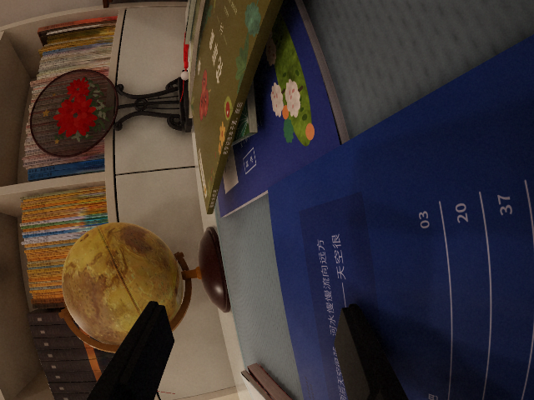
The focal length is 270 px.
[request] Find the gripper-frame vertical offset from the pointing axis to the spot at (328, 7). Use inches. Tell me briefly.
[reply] Move 5.4 in up.
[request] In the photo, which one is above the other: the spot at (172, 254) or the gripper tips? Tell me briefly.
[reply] In the photo, the spot at (172, 254) is above the gripper tips.
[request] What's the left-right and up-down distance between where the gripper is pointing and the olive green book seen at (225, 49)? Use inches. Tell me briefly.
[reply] It needs 0.9 in left and 5.2 in up.
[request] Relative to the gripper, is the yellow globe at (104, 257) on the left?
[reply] Yes
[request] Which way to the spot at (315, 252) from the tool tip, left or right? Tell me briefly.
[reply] The answer is right.
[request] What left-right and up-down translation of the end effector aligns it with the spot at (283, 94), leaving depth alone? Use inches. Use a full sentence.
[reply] Move 0.6 in right and 3.7 in up to align with the spot at (283, 94).
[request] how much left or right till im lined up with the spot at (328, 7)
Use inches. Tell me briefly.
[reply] Roughly 1.4 in right.
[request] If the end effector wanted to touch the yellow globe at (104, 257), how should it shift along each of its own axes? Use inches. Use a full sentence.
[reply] It's 8.2 in left, 3.3 in down and 7.3 in forward in the gripper's frame.
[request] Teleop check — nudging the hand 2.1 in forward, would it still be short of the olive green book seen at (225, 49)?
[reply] Yes
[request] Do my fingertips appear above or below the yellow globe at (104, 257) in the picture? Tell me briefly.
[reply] In the picture, the fingertips are below the yellow globe at (104, 257).
